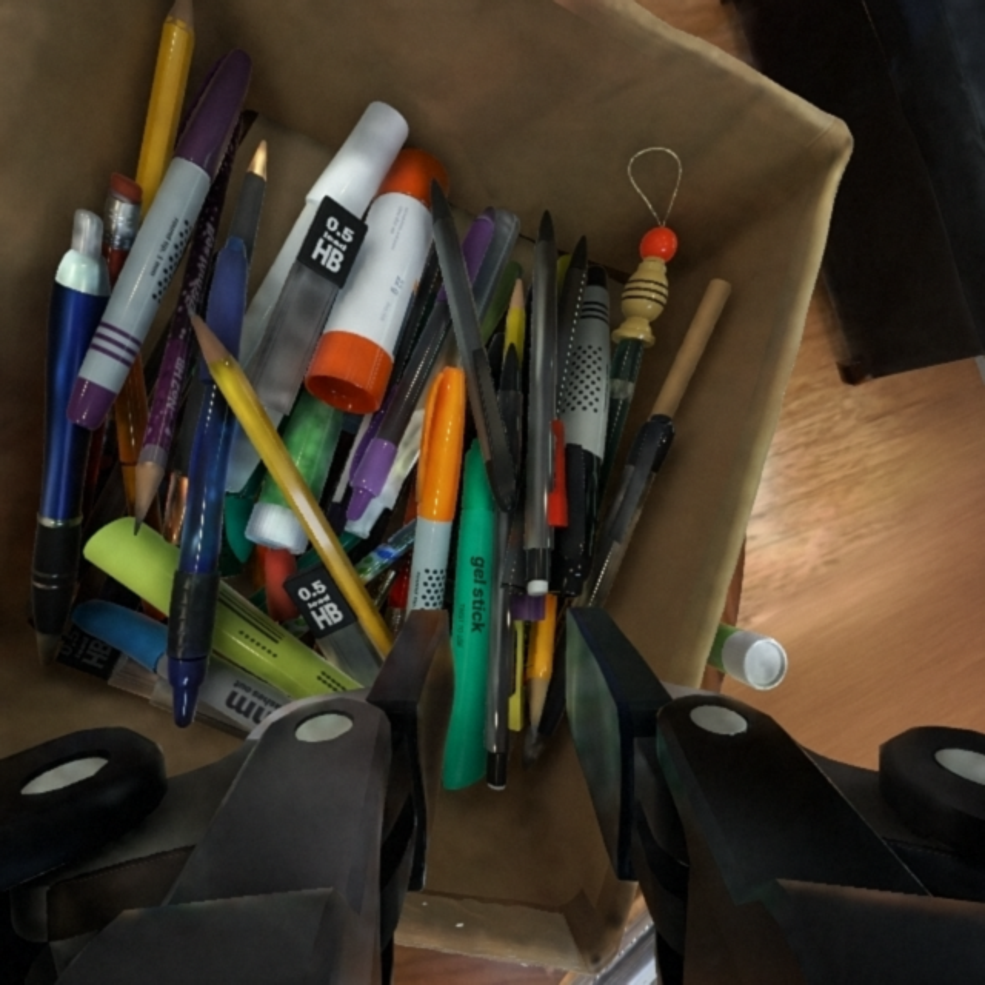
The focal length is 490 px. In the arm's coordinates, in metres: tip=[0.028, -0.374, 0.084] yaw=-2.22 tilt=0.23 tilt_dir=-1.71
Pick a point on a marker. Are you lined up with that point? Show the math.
Marker: at (424, 593)
Where the gripper would land: (460, 598)
Gap right in the image: about -0.012 m
Gap up in the image: about 0.001 m
Image right, in the arm's axes = (cos(yaw), sin(yaw)) = (cos(-2.22), sin(-2.22)) = (-0.605, -0.797)
Image up, in the arm's axes = (-sin(yaw), cos(yaw)) = (0.797, -0.605)
Move = gap right * image right + gap up * image up = -0.012 * (-0.605, -0.797) + 0.001 * (0.797, -0.605) = (0.008, 0.009) m
Target = tip + move = (0.028, -0.374) + (0.008, 0.009) = (0.036, -0.365) m
Length of the move = sqrt(0.008^2 + 0.009^2) = 0.012 m
Lined up (within 0.02 m)? 0.012 < 0.02, so yes
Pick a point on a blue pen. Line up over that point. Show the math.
Blue pen: at (190, 662)
Where the gripper would land: (460, 598)
Gap right in the image: about -0.078 m
Gap up in the image: about -0.014 m
Image right, in the arm's axes = (cos(yaw), sin(yaw)) = (cos(-2.22), sin(-2.22)) = (-0.605, -0.797)
Image up, in the arm's axes = (-sin(yaw), cos(yaw)) = (0.797, -0.605)
Move = gap right * image right + gap up * image up = -0.078 * (-0.605, -0.797) + (-0.014) * (0.797, -0.605) = (0.036, 0.071) m
Target = tip + move = (0.028, -0.374) + (0.036, 0.071) = (0.064, -0.303) m
Length of the move = sqrt(0.036^2 + 0.071^2) = 0.080 m
Lined up before the move (within 0.02 m)? 0.080 >= 0.02, so no
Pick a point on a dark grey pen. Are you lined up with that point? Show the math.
Dark grey pen: at (450, 248)
Where the gripper would land: (460, 598)
Gap right in the image: about -0.004 m
Gap up in the image: about 0.120 m
Image right, in the arm's axes = (cos(yaw), sin(yaw)) = (cos(-2.22), sin(-2.22)) = (-0.605, -0.797)
Image up, in the arm's axes = (-sin(yaw), cos(yaw)) = (0.797, -0.605)
Move = gap right * image right + gap up * image up = -0.004 * (-0.605, -0.797) + 0.120 * (0.797, -0.605) = (0.098, -0.069) m
Target = tip + move = (0.028, -0.374) + (0.098, -0.069) = (0.126, -0.443) m
Length of the move = sqrt(0.098^2 + (-0.069)^2) = 0.120 m
Lined up (within 0.02 m)? 0.120 >= 0.02, so no
